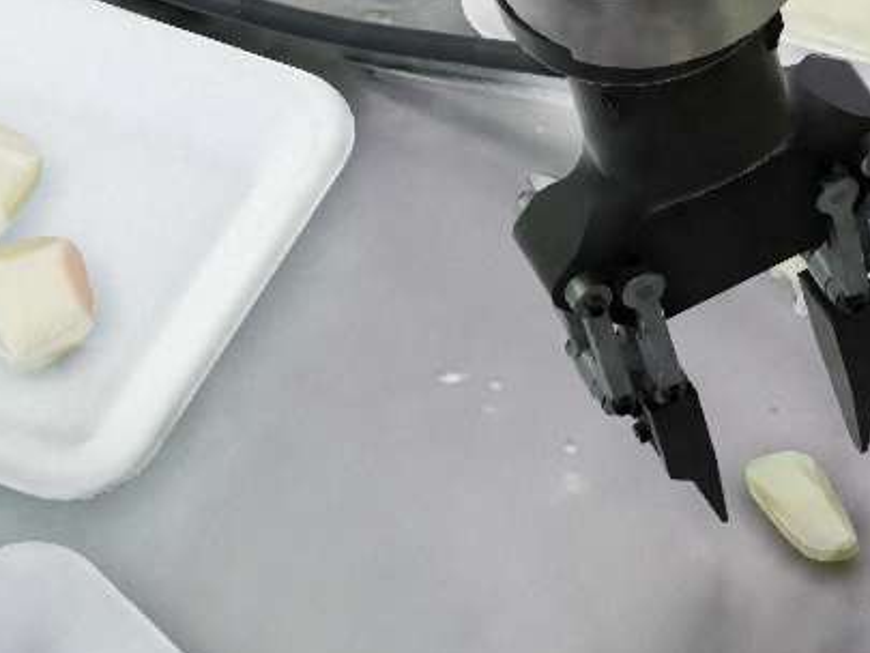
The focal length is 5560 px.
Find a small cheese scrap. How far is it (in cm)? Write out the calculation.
Position in the image: (793, 505)
Edges: (777, 527), (830, 485)
Apparent size = √((830 − 777)² + (527 − 485)²) = 68 px
Real size ≈ 1.8 cm
Depth = focal length × real size / apparent size = 5560 × 1.8 / 68 = 147.2 cm
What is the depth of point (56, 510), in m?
1.44
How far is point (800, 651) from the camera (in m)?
1.40
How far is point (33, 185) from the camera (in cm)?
149.1
